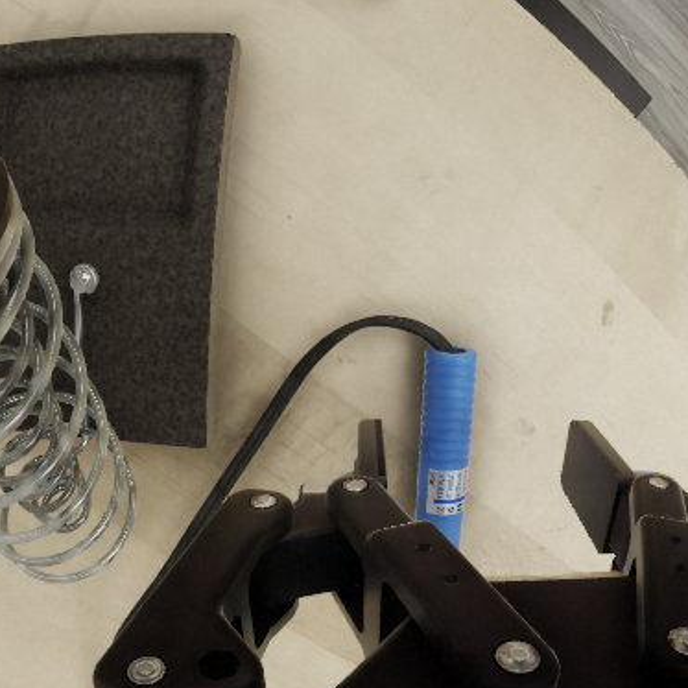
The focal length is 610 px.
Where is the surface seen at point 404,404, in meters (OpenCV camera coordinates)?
(0.020, 0.020, 0.201)

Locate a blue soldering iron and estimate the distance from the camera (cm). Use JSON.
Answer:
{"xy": [438, 506], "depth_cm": 18.9}

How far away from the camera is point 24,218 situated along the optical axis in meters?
0.092

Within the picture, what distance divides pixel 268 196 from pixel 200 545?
0.116m

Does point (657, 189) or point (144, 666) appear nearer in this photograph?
point (144, 666)

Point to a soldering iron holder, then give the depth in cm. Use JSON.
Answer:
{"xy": [0, 273], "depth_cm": 7.9}

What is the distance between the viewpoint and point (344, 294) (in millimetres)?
191

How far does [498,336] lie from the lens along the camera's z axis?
195 mm

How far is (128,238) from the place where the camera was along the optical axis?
0.169 m

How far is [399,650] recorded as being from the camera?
0.252ft

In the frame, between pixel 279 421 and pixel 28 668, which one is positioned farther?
pixel 28 668

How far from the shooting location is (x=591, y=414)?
202 millimetres

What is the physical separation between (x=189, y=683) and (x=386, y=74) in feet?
0.548

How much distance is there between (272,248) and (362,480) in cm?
9.2

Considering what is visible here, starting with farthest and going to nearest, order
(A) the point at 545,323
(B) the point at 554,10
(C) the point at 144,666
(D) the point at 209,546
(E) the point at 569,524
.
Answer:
(B) the point at 554,10 > (E) the point at 569,524 > (A) the point at 545,323 > (D) the point at 209,546 > (C) the point at 144,666

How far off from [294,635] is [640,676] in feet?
0.612

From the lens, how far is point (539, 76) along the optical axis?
17.2 centimetres

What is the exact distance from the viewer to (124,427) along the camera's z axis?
7.24 inches

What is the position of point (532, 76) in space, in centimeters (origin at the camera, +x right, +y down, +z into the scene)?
(5.7, -8.6, 17.2)
